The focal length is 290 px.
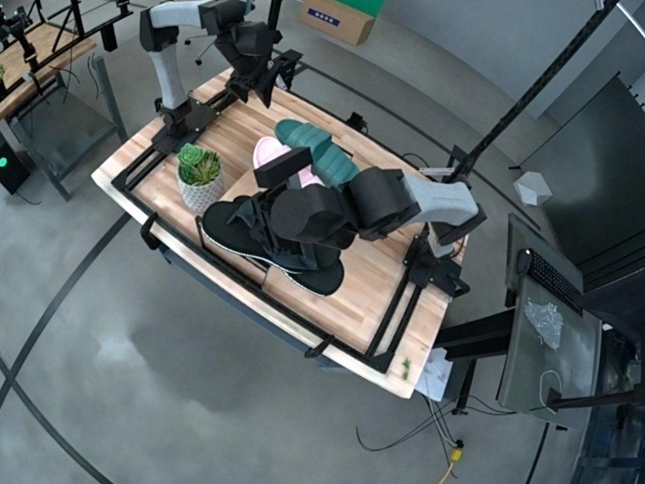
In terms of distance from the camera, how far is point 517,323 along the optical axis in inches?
29.13

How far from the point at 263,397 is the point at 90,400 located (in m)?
0.99

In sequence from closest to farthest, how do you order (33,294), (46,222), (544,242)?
1. (544,242)
2. (33,294)
3. (46,222)

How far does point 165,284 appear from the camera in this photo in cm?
143.0

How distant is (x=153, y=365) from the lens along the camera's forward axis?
4.080 ft

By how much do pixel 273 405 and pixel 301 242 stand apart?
3.801 ft

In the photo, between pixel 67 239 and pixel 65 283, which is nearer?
pixel 65 283

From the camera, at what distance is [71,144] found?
135.6 cm

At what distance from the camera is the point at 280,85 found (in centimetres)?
107.5

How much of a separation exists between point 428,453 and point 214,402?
4.262 ft

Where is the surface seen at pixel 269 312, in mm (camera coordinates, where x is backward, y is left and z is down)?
(-729, 139, 182)

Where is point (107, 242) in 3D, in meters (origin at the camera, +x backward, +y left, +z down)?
(-1.416, 1.294, 0.001)

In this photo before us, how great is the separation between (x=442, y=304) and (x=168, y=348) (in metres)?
1.32

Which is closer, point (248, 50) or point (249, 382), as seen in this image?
point (248, 50)

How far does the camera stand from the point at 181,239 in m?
0.72

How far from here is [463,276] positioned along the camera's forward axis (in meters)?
1.95

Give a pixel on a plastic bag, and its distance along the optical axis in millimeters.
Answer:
[549,320], 713 millimeters

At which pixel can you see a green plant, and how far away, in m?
[190,172], 0.663 m

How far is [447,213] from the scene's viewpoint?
0.43m
